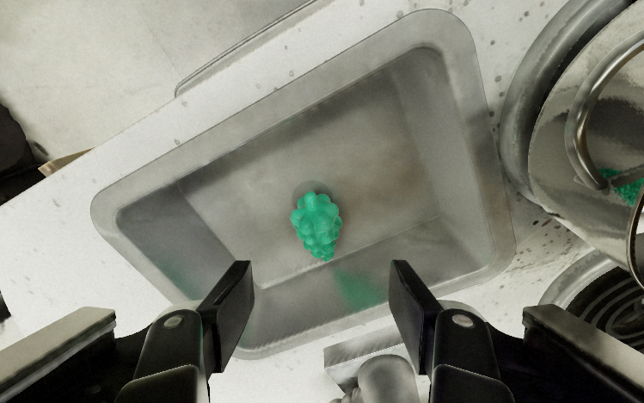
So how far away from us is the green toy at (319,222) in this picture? 20.4 cm
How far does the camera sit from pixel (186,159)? 15.3 cm
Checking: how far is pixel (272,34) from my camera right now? 23.8 cm
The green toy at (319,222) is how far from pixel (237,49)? 18.1 cm
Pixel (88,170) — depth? 15.9 cm
